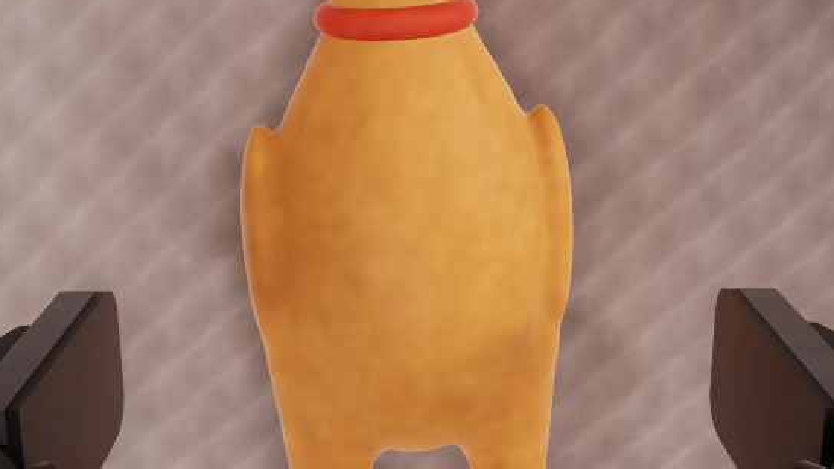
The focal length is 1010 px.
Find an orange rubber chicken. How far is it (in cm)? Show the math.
Pixel: (378, 238)
Edges: (248, 140), (562, 140)
Apparent span = 562 - 248 = 314 px
Actual span: about 4.6 cm
Distance = focal length * actual span / apparent span = 1010 * 4.6 / 314 = 14.8 cm
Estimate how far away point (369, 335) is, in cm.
14.3
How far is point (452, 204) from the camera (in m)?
0.139
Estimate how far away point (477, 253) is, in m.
0.141
